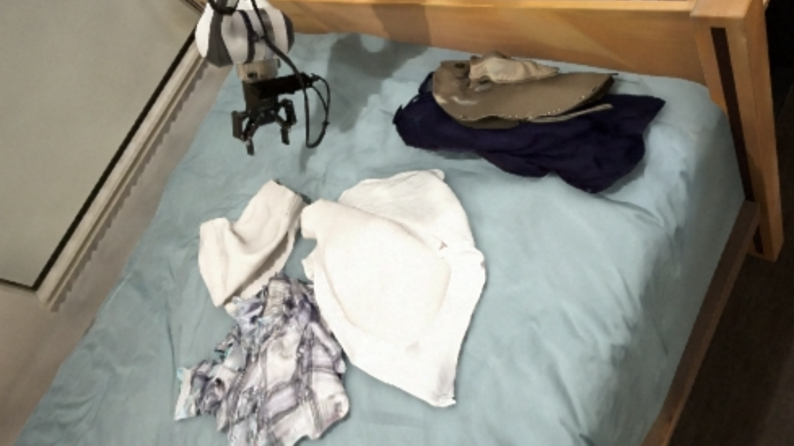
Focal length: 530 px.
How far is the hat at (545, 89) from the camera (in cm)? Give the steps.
True span ≈ 33.2 cm
Edge pixels: (433, 89), (608, 89)
Span in the image = 608 − 433 = 175 px
Distance = focal length × true span ÷ span in the image = 530 × 33.2 ÷ 175 = 100.5 cm
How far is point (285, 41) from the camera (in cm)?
101.8
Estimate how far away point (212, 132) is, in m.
1.65
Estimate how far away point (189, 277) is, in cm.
138.3
